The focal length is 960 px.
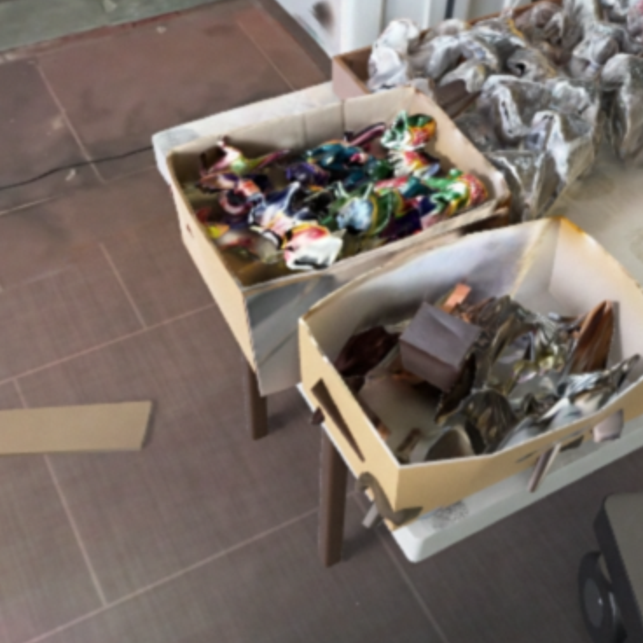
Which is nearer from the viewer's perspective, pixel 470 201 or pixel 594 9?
pixel 470 201

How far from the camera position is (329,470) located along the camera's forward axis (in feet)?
5.012

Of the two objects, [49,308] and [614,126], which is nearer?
[614,126]

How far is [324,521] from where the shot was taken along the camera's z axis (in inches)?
65.61

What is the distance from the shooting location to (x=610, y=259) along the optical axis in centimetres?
112.4

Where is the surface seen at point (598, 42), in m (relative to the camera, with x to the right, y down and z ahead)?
(0.421, -0.423, 1.449)

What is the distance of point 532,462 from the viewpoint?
1062 mm

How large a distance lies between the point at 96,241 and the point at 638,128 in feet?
4.459

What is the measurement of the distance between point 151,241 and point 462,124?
114.4cm

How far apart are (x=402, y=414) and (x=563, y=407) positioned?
19.6 cm

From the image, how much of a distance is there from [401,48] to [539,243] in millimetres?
444

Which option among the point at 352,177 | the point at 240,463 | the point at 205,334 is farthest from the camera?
the point at 205,334

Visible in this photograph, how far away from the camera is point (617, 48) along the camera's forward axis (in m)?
1.485

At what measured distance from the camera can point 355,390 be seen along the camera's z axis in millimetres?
1081

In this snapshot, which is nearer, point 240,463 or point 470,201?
point 470,201

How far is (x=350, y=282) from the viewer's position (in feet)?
3.597

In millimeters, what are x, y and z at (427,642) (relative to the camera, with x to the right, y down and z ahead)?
(186, 564, 1693)

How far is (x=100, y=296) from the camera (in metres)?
2.196

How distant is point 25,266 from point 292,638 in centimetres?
109.0

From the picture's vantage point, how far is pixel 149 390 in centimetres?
202.9

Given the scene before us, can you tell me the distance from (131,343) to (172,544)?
19.60 inches

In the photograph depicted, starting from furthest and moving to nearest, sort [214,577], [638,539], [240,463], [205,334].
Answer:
[205,334] > [240,463] > [214,577] > [638,539]

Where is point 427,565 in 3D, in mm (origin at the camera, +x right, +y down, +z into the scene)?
(196, 453, 1787)
